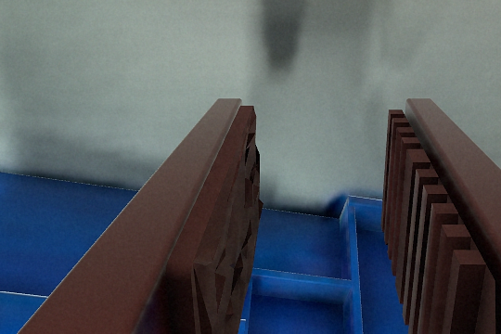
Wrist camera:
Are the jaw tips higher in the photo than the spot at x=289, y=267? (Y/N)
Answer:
Y
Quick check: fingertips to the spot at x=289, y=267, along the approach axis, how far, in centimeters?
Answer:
4.9 cm
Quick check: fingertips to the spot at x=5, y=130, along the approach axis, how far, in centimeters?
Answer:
6.0 cm
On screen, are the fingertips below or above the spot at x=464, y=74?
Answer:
Below
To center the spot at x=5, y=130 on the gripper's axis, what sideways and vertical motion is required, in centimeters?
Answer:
Left by 9.1 cm, down by 1.6 cm
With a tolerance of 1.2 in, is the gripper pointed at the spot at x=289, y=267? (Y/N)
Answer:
N
